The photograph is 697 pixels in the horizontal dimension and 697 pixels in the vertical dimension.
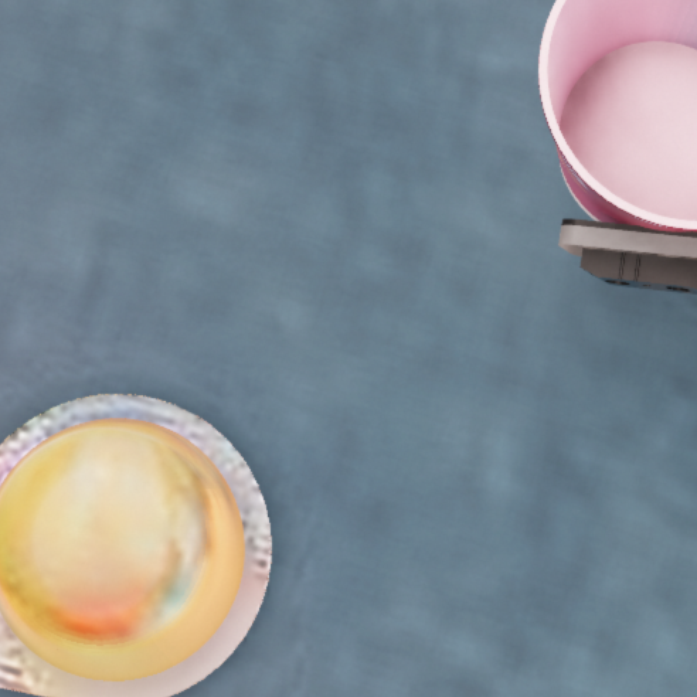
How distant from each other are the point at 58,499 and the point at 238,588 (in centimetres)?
7.2

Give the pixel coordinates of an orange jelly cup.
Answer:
(143, 561)

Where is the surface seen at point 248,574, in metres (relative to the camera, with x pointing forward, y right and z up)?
(0.924, -0.029, -0.065)

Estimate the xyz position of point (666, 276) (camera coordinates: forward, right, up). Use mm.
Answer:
(796, 80, 18)

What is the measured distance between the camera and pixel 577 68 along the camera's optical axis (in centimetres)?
83.3

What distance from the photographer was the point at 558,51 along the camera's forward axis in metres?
0.787

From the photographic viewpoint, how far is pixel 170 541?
87.5 centimetres

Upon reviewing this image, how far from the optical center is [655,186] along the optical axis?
84.2cm

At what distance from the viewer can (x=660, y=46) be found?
2.776ft

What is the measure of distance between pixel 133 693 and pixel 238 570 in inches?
1.83

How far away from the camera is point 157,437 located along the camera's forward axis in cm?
90.1

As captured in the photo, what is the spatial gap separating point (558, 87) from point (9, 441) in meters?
0.213

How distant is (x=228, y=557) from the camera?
0.902 meters

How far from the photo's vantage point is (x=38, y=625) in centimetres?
87.8
